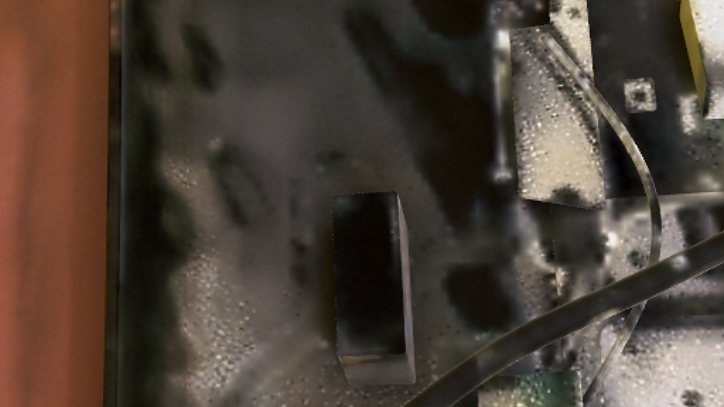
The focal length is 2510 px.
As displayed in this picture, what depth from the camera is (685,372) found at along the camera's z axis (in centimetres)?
51.6

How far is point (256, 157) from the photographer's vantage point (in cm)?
53.9

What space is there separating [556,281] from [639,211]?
0.024 m

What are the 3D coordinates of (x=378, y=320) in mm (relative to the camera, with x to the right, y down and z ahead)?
(3, 24, 508)

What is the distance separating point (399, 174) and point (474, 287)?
0.030 meters

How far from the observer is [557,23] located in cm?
53.9

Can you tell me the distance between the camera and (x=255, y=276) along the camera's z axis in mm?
528

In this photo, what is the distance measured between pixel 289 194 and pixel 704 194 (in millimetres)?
88

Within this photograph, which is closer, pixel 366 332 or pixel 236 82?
pixel 366 332

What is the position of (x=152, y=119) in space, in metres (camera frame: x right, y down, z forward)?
(-0.044, -0.018, 0.529)

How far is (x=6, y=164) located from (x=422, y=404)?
0.443ft

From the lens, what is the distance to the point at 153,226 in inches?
20.46

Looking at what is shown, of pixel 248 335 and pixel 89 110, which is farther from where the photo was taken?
pixel 89 110

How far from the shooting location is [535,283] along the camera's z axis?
52.9cm

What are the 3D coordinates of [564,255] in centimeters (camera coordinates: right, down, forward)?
(4.3, 1.1, 53.0)

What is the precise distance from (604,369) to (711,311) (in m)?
0.031

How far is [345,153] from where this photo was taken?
0.540 meters

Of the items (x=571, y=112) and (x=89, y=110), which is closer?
(x=571, y=112)

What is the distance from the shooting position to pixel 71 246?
552 mm

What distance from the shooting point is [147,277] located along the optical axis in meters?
0.514

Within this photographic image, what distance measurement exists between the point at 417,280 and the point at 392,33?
0.057 m
